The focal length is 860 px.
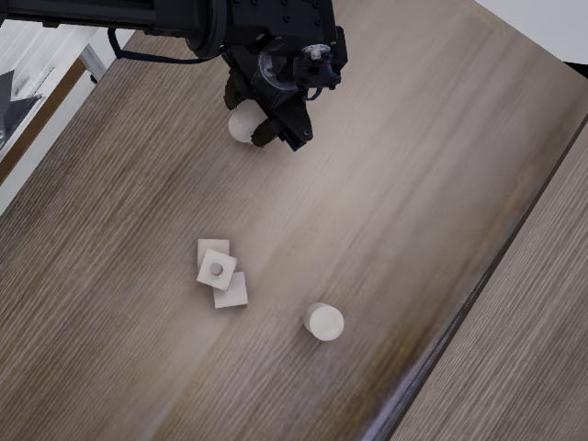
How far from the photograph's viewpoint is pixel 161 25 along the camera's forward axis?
0.51 meters

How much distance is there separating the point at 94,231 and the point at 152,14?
342 mm

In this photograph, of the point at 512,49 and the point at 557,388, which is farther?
the point at 512,49

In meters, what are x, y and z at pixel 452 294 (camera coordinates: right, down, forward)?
(0.151, 0.070, 0.820)

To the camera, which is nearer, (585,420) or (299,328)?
(585,420)

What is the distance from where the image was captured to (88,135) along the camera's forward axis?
81.4 centimetres

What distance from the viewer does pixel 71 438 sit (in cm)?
79.4

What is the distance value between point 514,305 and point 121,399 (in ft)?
1.20

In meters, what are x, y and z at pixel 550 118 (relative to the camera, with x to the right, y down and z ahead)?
(0.250, -0.100, 0.836)

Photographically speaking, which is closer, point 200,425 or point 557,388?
point 557,388

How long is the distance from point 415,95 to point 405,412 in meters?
0.32

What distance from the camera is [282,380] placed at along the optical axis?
80.7 cm

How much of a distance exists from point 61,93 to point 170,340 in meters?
0.69

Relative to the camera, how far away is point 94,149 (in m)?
0.81

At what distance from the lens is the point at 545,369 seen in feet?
2.25

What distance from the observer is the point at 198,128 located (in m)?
0.82

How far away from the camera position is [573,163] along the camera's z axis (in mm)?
697
